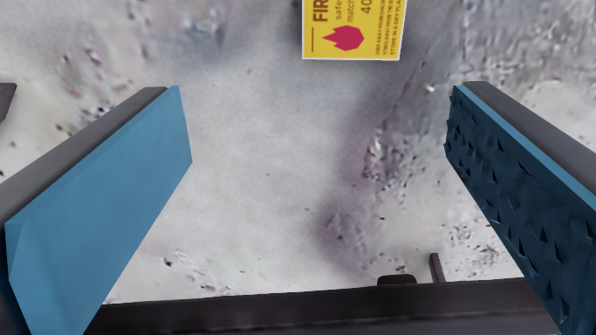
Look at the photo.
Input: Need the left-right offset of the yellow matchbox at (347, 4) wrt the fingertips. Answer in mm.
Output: right 14mm
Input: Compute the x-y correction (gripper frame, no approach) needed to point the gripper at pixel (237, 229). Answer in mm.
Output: left 57mm; down 139mm
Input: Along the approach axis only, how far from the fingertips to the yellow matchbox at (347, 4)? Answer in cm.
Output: approximately 10cm
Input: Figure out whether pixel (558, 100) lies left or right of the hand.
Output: right
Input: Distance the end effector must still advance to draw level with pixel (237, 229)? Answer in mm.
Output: approximately 142mm
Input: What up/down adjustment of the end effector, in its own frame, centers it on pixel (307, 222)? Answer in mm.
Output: down 133mm
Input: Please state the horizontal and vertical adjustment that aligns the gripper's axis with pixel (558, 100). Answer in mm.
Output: right 139mm; down 38mm
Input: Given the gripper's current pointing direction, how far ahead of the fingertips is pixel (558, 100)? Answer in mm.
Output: approximately 128mm
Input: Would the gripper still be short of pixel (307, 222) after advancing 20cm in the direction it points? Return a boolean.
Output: false
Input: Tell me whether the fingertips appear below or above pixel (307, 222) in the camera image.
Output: above
